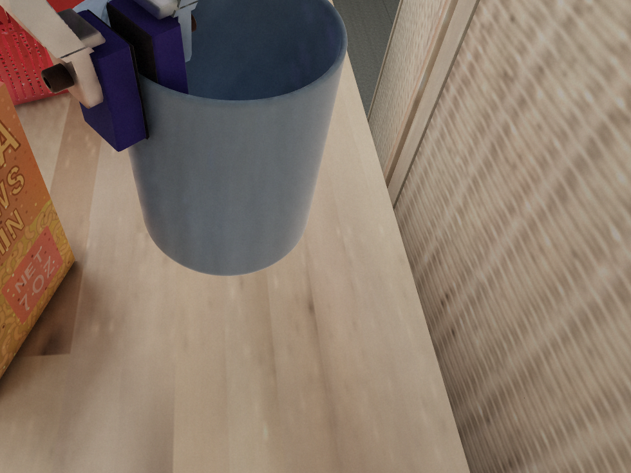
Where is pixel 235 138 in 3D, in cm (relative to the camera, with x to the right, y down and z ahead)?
(-2.4, -3.0, 15.9)

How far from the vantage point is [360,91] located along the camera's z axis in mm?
1863

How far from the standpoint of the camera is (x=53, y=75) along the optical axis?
13.5 cm

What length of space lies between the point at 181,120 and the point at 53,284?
0.266 meters

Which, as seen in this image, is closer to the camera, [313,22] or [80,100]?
[80,100]

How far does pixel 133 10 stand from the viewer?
145 mm

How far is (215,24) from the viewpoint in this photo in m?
0.210

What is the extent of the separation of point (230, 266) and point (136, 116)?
82mm

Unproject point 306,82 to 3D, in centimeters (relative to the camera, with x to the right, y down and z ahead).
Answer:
(-0.4, -6.4, 21.6)

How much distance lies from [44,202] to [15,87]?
0.653ft

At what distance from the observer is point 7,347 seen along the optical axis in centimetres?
32.9

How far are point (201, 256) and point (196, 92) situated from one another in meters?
0.075

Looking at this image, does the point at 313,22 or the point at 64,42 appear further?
the point at 313,22

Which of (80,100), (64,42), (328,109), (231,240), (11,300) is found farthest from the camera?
(11,300)

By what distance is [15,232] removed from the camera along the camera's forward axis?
0.307m

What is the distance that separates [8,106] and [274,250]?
6.70 inches

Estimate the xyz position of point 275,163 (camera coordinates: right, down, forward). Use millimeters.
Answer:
(-13, -24, 174)

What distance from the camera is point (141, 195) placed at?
20.7 cm

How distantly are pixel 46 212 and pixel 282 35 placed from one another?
0.698 feet

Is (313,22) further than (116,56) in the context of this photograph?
Yes

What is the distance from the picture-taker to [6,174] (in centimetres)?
28.6

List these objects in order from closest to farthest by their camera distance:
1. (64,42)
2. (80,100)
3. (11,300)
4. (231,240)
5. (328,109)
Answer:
(64,42)
(80,100)
(328,109)
(231,240)
(11,300)

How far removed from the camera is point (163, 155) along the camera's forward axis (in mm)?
171
